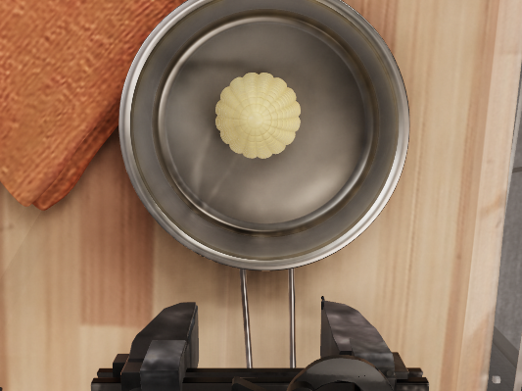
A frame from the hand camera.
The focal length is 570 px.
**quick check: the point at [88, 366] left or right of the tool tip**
left

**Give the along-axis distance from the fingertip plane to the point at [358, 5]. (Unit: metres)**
0.022

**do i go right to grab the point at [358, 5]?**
Yes

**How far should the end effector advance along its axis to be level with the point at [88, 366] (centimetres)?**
2.3

